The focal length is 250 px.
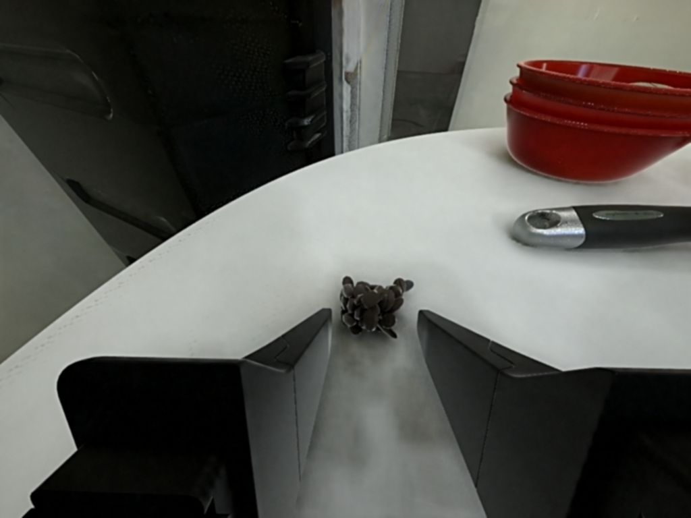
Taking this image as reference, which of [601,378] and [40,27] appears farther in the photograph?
[40,27]

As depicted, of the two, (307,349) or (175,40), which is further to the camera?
(175,40)

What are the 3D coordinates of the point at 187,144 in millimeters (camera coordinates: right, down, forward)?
(-179, -130, 281)

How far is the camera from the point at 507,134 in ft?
0.89

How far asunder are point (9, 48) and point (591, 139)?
2.196ft

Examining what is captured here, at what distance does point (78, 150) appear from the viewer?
388 mm

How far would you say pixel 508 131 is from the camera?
264mm

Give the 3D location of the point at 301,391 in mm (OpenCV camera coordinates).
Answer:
(-12, 35, 65)

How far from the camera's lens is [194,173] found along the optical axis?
299 mm

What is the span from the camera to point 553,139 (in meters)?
0.22

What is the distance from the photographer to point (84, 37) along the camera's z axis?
23.0 cm

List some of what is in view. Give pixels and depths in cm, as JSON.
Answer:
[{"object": "red bowl", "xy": [557, 136], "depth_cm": 21.4}, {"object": "clump beans", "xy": [361, 315], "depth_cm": 11.0}, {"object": "black ladle", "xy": [587, 235], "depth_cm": 15.8}]

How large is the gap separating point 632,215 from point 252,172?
403 millimetres

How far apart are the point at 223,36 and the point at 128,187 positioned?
26.2 centimetres

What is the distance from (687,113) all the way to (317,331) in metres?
0.29

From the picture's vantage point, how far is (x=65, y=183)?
0.53 m

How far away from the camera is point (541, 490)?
4.6 cm

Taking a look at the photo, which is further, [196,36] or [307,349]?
[196,36]
